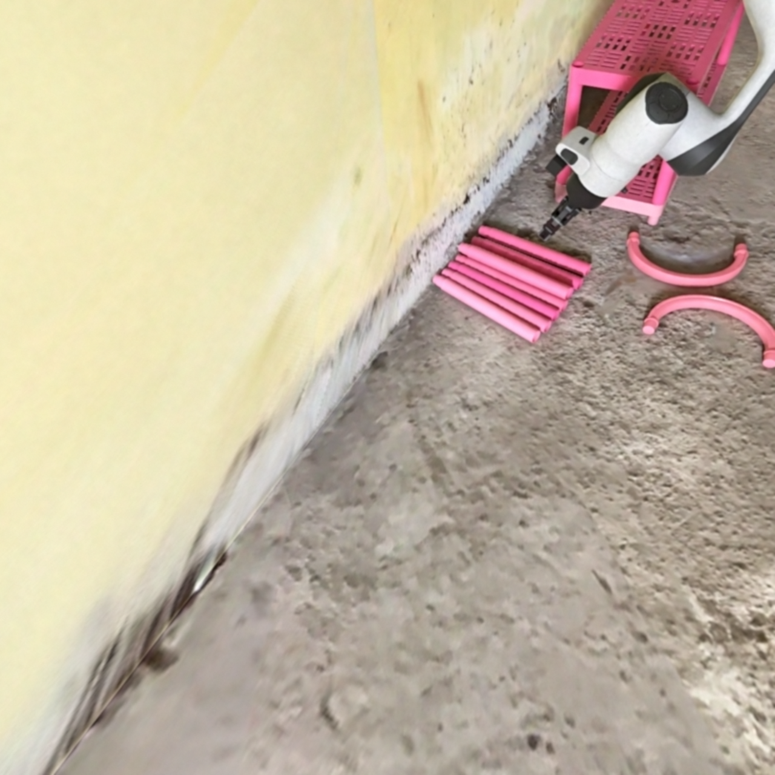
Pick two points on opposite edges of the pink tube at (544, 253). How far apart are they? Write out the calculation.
Real size: about 24.9 cm
Edges: (479, 229), (589, 270)
Apparent size = sqrt((589 - 479)^2 + (270 - 229)^2) = 117 px
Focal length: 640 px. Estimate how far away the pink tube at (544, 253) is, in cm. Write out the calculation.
Distance = focal length * real size / apparent size = 640 * 24.9 / 117 = 136.2 cm
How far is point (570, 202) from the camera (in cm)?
111.7
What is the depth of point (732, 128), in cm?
98.4
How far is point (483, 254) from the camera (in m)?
1.27
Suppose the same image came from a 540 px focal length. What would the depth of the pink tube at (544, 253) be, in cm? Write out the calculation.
Distance = focal length * real size / apparent size = 540 * 24.9 / 117 = 114.9 cm
